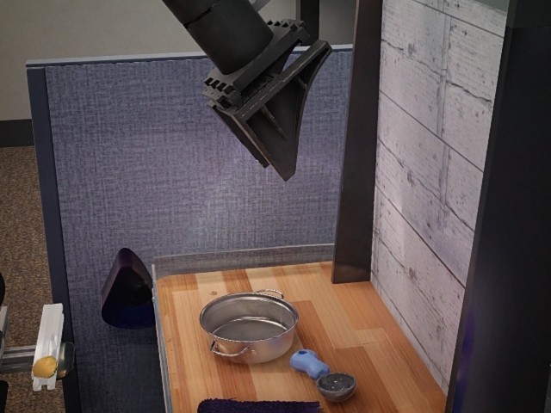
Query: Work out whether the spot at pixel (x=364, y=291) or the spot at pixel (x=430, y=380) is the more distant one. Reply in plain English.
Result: The spot at pixel (x=364, y=291), it's more distant.
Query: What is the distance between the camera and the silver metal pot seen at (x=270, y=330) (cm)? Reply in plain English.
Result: It's 83.7 centimetres away.
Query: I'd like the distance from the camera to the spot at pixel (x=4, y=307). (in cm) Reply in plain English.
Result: Its depth is about 88.4 centimetres.
